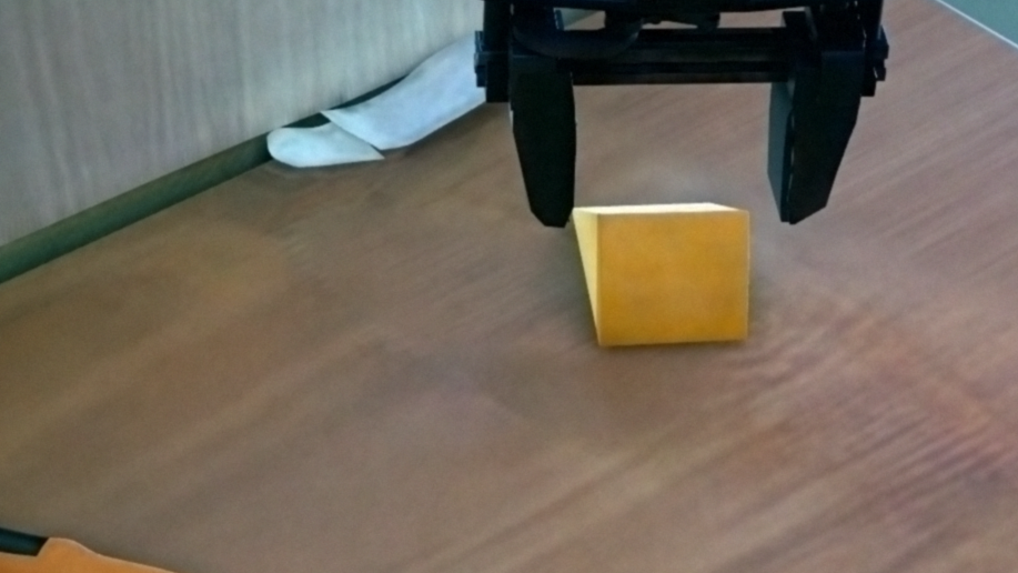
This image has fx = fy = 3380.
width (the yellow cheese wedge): 1.7 inches.
